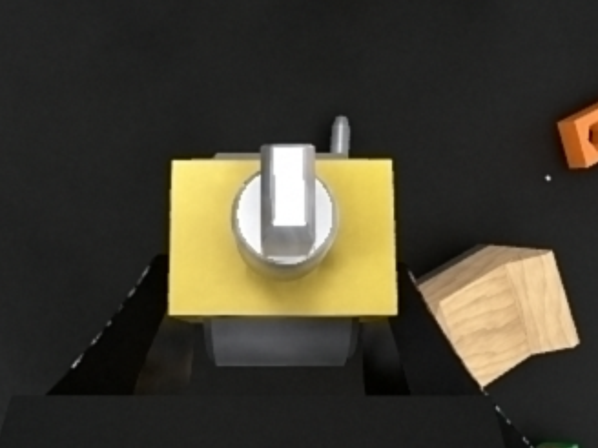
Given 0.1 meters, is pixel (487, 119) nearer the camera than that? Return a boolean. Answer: false
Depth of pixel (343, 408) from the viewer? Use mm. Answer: 65 millimeters
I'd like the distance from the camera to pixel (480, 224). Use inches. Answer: 10.3 inches
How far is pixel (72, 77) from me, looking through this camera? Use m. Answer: 0.190 meters
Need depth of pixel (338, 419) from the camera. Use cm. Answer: 6.4 centimeters
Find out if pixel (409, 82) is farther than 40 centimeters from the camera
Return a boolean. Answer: false
